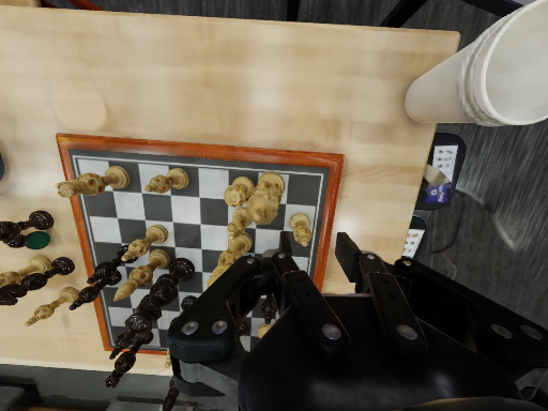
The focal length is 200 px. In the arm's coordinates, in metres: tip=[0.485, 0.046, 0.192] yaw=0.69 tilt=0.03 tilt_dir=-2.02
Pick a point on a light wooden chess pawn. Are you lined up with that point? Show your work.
Light wooden chess pawn: pixel (299, 224)
Spot straight below the gripper: (299, 203)
Error right in the image ≈ -0.001 m
Error up in the image ≈ -0.022 m
Image right, in the arm's axes = (cos(yaw), sin(yaw)) = (cos(0.69), sin(0.69)) = (0.771, 0.637)
Image up, in the arm's axes = (-sin(yaw), cos(yaw)) = (-0.637, 0.771)
Move = error right × image right + error up × image up = -0.001 × (0.771, 0.637) + (-0.022) × (-0.637, 0.771) = (0.013, -0.018) m
Goal = tip + move = (0.485, 0.046) + (0.013, -0.018) = (0.498, 0.028) m
Distance to move = √(0.013² + (-0.018)²) = 0.022 m
Lined up (within 0.02 m)? 0.022 ≥ 0.02, so no
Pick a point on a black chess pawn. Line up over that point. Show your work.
Black chess pawn: pixel (88, 297)
Spot straight below the gripper: (299, 203)
Error right in the image ≈ -0.277 m
Error up in the image ≈ -0.122 m
Image right, in the arm's axes = (cos(yaw), sin(yaw)) = (cos(0.69), sin(0.69)) = (0.771, 0.637)
Image up, in the arm's axes = (-sin(yaw), cos(yaw)) = (-0.637, 0.771)
Move = error right × image right + error up × image up = -0.277 × (0.771, 0.637) + (-0.122) × (-0.637, 0.771) = (-0.136, -0.271) m
Goal = tip + move = (0.485, 0.046) + (-0.136, -0.271) = (0.349, -0.225) m
Distance to move = √((-0.136)² + (-0.271)²) = 0.303 m
Lined up already (within 0.02 m)? 0.303 ≥ 0.02, so no
